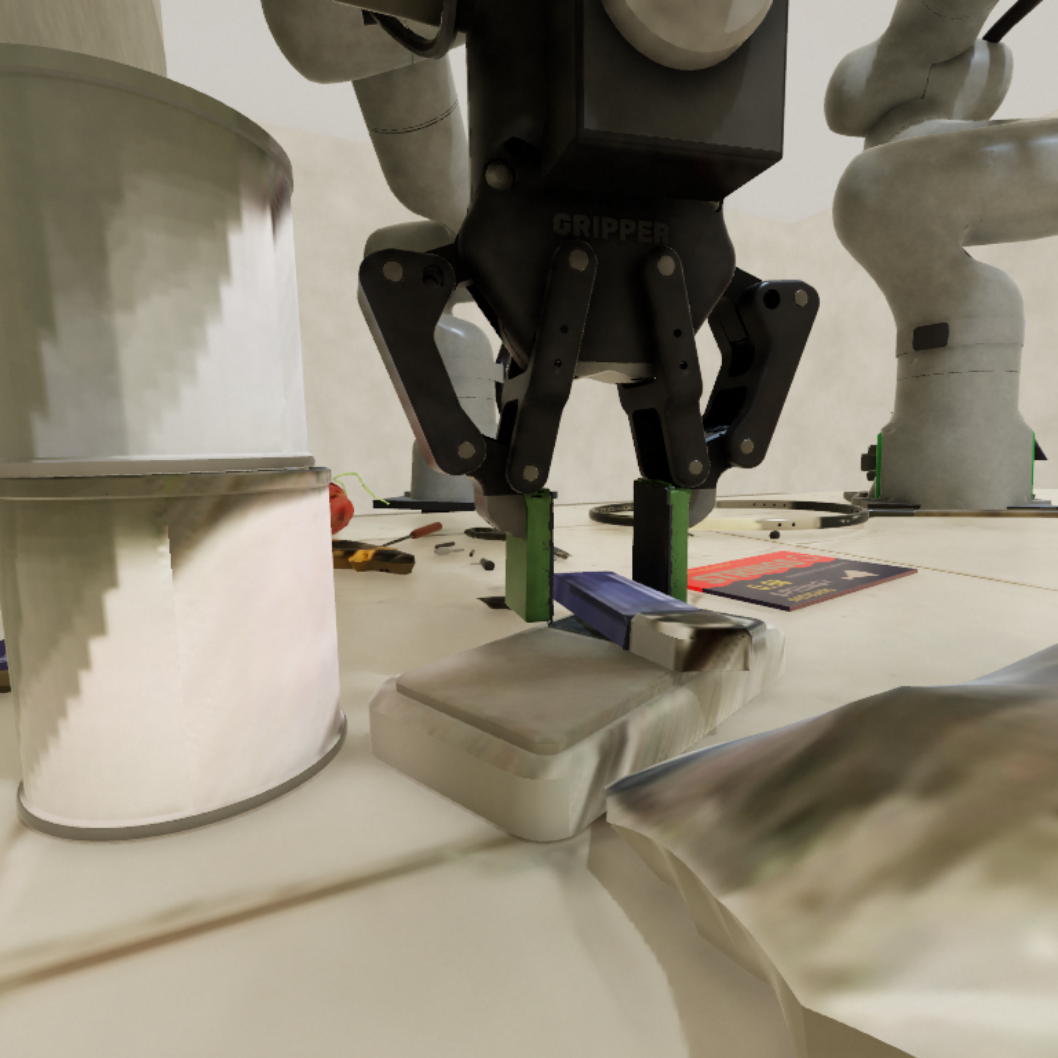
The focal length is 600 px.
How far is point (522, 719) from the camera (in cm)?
11.8
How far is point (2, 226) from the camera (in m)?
0.096
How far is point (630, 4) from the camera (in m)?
0.115
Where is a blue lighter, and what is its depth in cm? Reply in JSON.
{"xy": [639, 617], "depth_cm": 15.1}
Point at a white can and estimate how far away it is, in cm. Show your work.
Position in the image: (211, 634)
Edges: (161, 475), (185, 830)
Size in pixels = √((185 − 161)² + (830 − 475)²) = 356 px
True size ≈ 6.7 cm
Distance = focal length × true size / size in pixels = 600 × 6.7 / 356 = 11.3 cm
